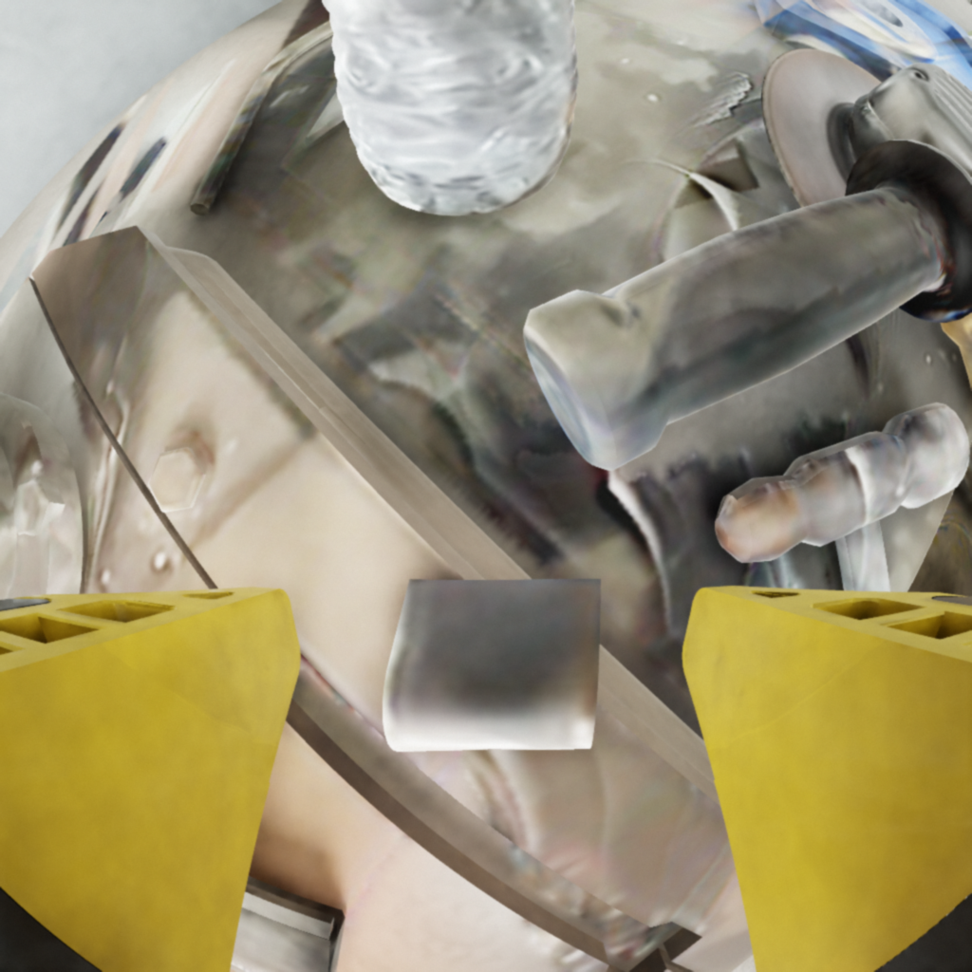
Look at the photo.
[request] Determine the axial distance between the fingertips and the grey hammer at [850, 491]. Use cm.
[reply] 4 cm
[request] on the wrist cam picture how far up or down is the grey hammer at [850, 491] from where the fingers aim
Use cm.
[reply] up 1 cm
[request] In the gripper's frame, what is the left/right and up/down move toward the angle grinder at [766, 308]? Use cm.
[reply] right 5 cm and up 5 cm
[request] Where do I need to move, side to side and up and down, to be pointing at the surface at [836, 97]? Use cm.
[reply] right 14 cm and up 15 cm
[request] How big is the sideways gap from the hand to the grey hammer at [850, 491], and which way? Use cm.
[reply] right 9 cm
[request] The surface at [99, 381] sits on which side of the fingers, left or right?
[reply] left
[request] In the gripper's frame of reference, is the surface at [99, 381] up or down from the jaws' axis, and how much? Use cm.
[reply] up 4 cm
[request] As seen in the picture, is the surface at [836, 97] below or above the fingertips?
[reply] above
